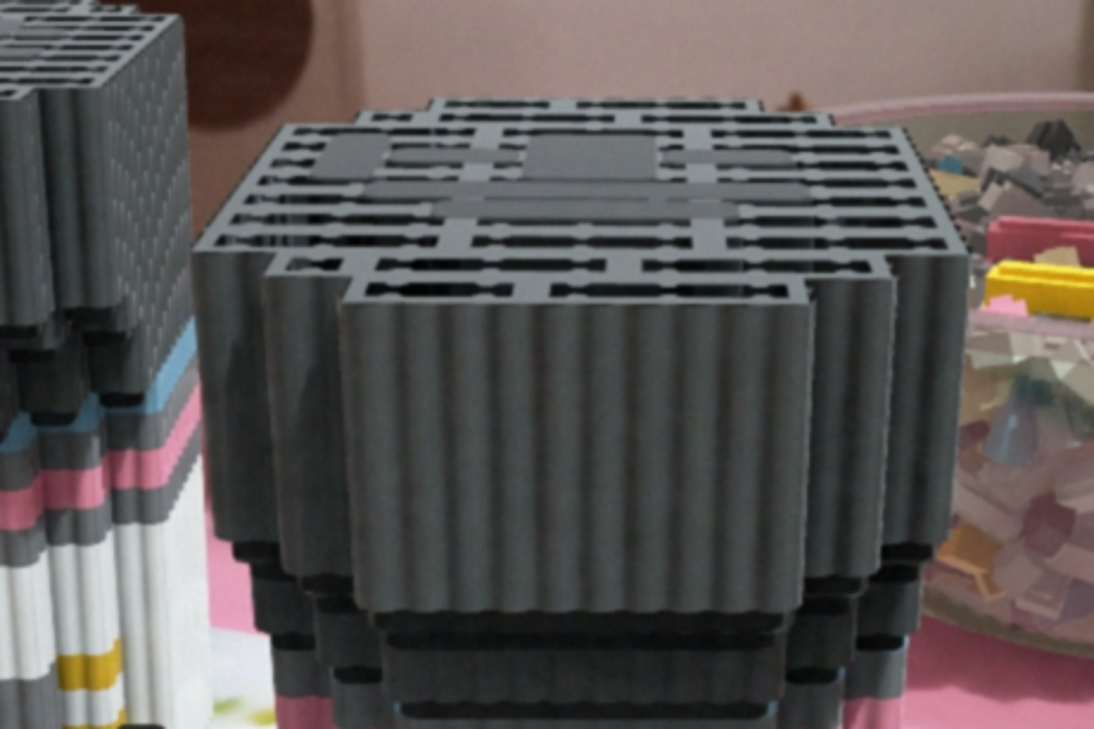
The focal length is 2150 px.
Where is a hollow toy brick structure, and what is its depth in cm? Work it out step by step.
Location: (584, 606)
Endpoints: (214, 533), (956, 467)
Size in the image = sqrt((956 - 214)^2 + (533 - 467)^2) = 745 px
Physical size: about 6.2 cm
Depth = focal length * physical size / size in the image = 2150 * 6.2 / 745 = 17.9 cm
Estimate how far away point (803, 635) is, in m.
0.192
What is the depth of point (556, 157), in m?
0.205
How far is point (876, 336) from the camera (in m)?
0.168
